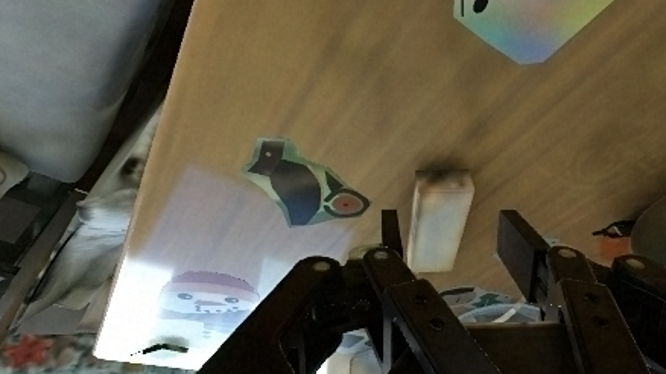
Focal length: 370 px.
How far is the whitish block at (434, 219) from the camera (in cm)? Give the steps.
Real size ≈ 2.8 cm
Edges: (410, 217), (465, 223)
Apparent size = √((465 − 410)² + (223 − 217)²) = 55 px
Distance = focal length × real size ÷ apparent size = 370 × 2.8 ÷ 55 = 18.8 cm
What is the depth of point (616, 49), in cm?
13.8
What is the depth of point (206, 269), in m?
0.236
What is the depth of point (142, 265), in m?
0.229
